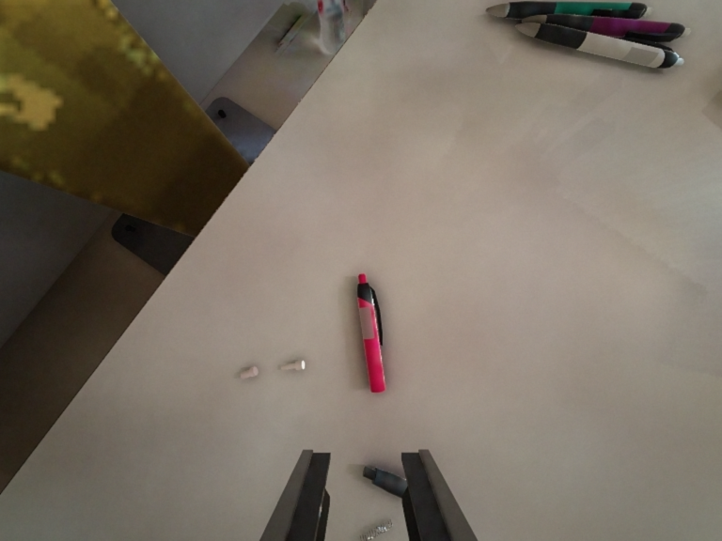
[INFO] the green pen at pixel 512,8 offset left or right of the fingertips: 12.2cm to the right
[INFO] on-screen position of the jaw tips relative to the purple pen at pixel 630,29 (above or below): below
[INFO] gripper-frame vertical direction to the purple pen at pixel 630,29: up
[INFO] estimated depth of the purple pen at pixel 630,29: 20.2cm
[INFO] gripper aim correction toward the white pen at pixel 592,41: 18.5cm to the right, then 28.0cm up
